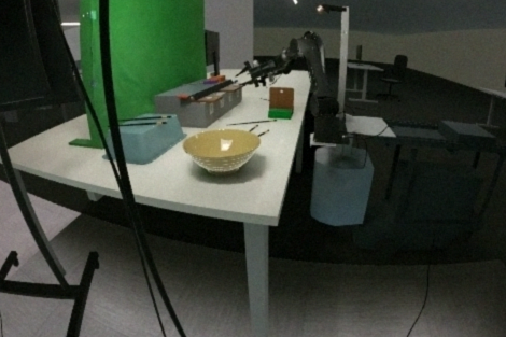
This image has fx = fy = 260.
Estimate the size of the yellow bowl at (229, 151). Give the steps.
Physical size ≈ 17.8 cm
Edges: (186, 152), (255, 152)
Size in pixels = 255 - 186 = 69 px
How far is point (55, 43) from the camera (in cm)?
50.8
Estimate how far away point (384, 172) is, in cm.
235.6
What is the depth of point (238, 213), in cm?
56.5
